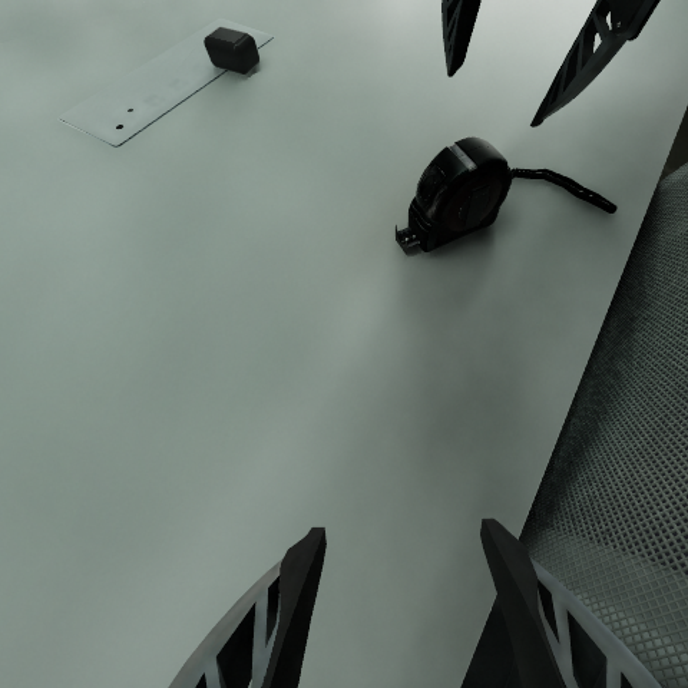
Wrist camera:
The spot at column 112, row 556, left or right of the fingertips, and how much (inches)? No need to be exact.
Left: 8 inches

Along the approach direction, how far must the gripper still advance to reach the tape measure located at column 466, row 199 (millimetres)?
Approx. 257 millimetres

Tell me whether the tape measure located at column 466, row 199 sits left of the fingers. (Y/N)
N

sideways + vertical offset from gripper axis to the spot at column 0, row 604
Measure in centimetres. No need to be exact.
Left: 26 centimetres and down: 14 centimetres

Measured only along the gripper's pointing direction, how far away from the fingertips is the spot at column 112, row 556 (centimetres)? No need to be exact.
Approx. 9 centimetres

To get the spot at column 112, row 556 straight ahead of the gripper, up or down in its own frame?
Down

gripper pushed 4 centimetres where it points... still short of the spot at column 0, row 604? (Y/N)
Y

